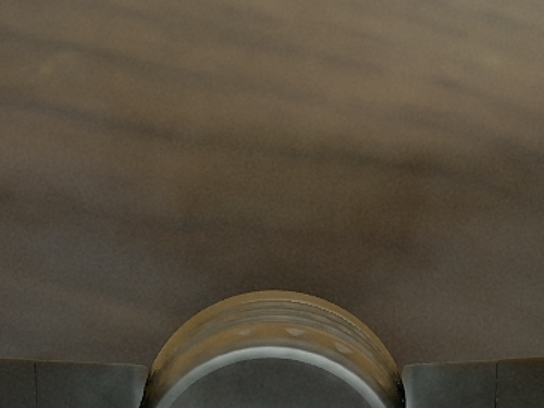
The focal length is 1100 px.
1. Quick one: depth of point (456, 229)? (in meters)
about 0.178 m
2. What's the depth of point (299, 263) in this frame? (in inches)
about 7.1 in
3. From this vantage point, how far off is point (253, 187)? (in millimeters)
about 176 mm
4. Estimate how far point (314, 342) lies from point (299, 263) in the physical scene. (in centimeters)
about 3.9 cm
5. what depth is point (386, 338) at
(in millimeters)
about 186 mm
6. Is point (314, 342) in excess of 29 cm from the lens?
no
